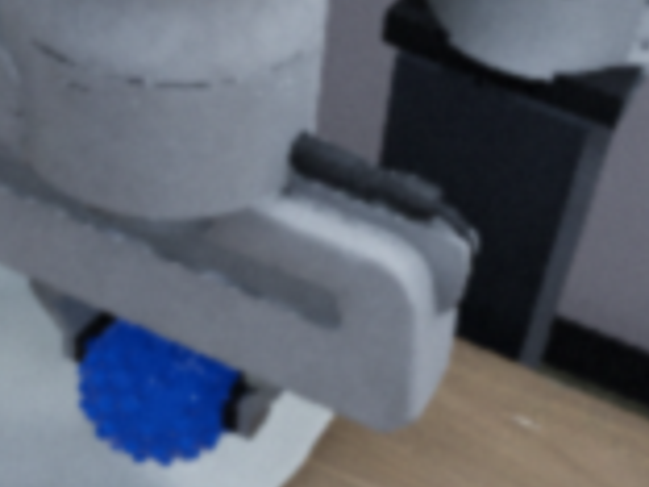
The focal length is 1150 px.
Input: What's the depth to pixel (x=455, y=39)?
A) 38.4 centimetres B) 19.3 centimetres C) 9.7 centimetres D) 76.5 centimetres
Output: D)
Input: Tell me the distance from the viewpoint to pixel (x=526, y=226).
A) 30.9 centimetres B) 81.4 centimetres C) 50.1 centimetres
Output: B)
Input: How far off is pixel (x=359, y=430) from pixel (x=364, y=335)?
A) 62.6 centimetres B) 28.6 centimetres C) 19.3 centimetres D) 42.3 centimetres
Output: C)
